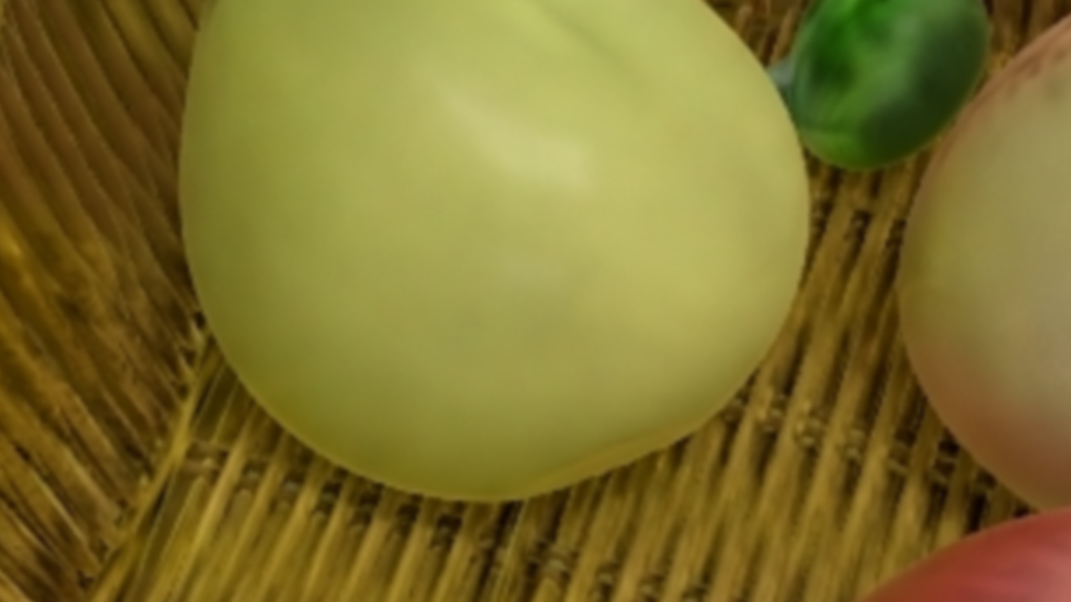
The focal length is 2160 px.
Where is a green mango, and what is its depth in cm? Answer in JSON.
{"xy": [474, 306], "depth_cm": 25.5}
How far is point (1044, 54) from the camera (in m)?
0.265
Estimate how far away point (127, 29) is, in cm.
29.6
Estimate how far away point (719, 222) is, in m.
0.256
